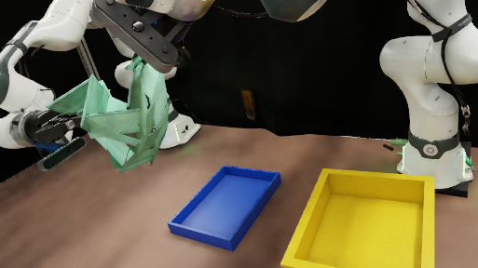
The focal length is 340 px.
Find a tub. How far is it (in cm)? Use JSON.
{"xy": [338, 242], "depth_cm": 83.6}
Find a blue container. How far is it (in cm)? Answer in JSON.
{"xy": [201, 215], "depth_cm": 104.5}
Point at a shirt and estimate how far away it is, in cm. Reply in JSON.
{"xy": [102, 126], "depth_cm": 54.8}
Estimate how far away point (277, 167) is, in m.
1.201
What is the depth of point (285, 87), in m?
1.308
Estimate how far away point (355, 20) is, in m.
1.066
